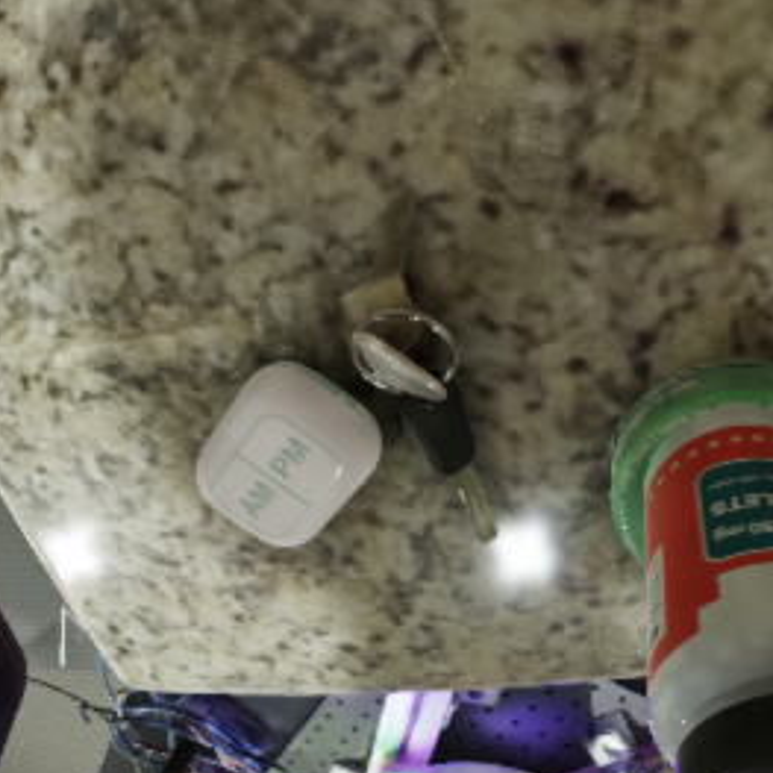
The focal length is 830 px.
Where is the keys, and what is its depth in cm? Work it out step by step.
Location: (451, 448)
Edges: (373, 383), (458, 361)
Size in pixels = √((458 − 373)² + (383 − 361)²) = 88 px
Actual size ≈ 2.5 cm
Depth = focal length × actual size ÷ size in pixels = 830 × 2.5 ÷ 88 = 23.6 cm
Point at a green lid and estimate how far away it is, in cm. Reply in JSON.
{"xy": [648, 424], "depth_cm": 21.4}
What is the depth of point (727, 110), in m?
0.185
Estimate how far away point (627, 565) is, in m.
0.255
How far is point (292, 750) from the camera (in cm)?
70.3
